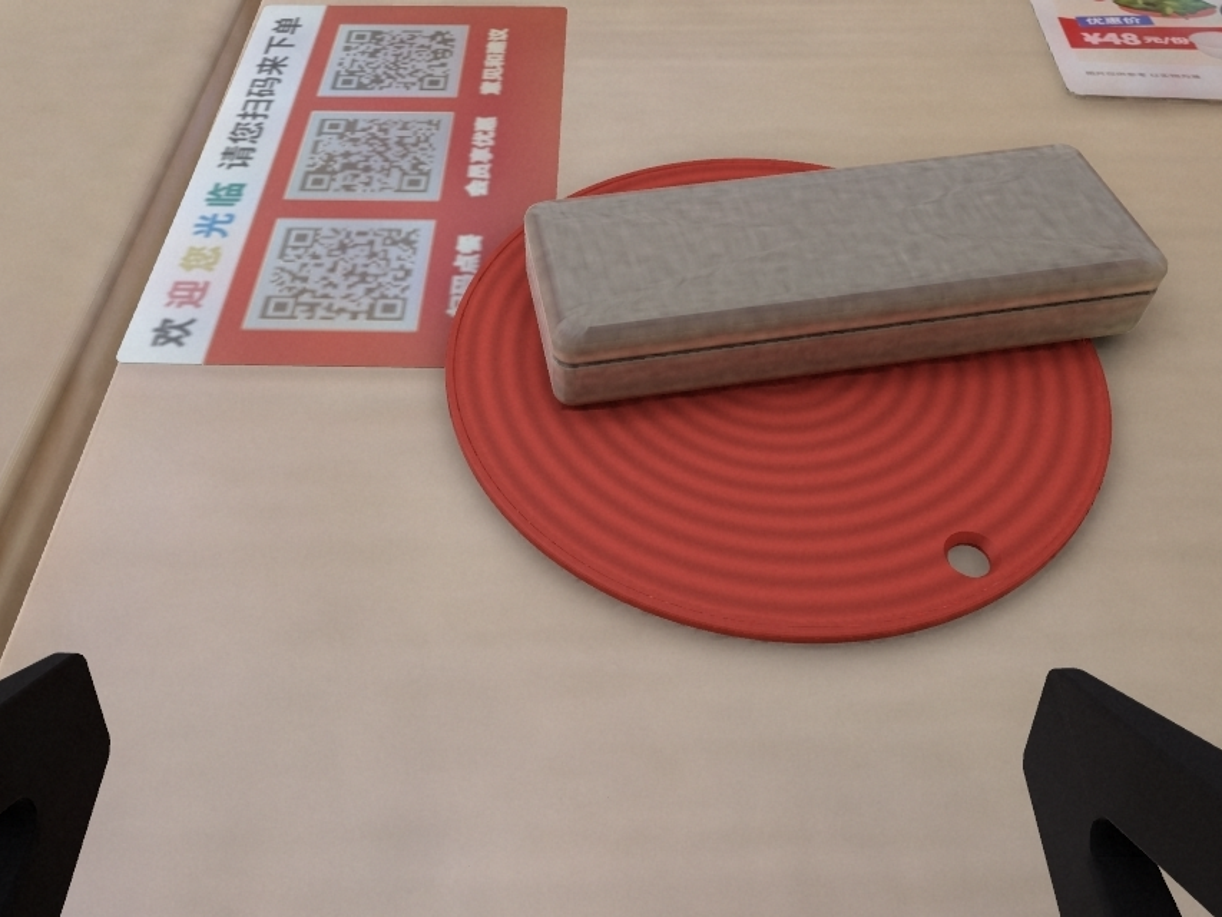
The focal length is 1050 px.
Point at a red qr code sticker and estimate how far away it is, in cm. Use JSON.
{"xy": [434, 129], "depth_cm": 36.4}
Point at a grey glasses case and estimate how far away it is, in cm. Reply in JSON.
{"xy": [853, 254], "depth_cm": 27.4}
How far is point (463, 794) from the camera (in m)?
0.214
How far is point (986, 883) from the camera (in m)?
0.202
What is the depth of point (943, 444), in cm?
26.7
